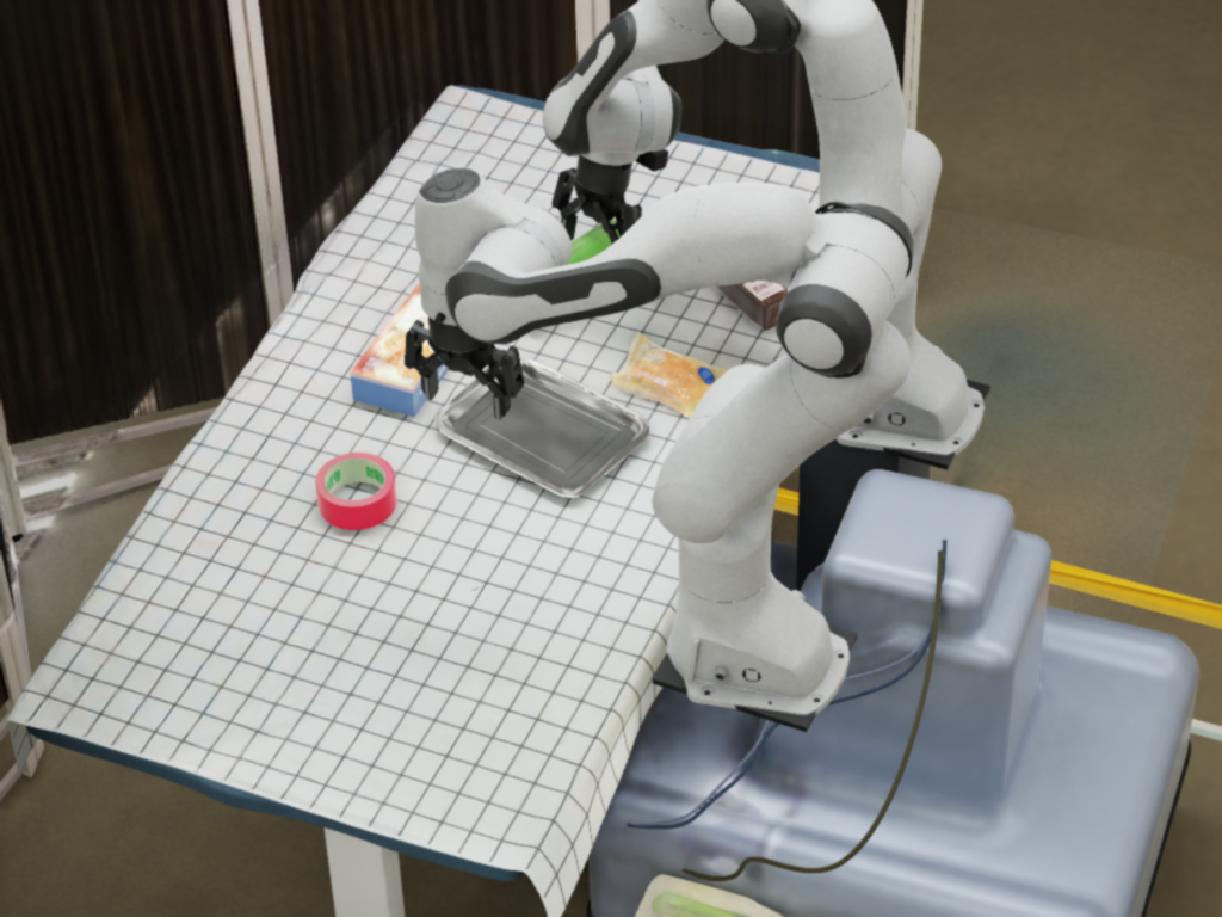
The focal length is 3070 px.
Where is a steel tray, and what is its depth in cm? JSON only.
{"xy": [539, 426], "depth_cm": 408.8}
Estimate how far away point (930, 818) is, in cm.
403.8
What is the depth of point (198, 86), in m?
4.654
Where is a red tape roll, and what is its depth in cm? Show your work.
Position in the image: (338, 477)
Edges: (317, 496), (396, 486)
Size in pixels = √((396 − 317)² + (496 − 486)²) = 80 px
Actual size ≈ 10.2 cm
Distance from the camera = focal length × actual size / size in pixels = 3070 × 10.2 / 80 = 391.4 cm
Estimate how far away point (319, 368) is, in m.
4.192
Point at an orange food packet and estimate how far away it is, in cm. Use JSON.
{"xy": [647, 367], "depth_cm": 413.9}
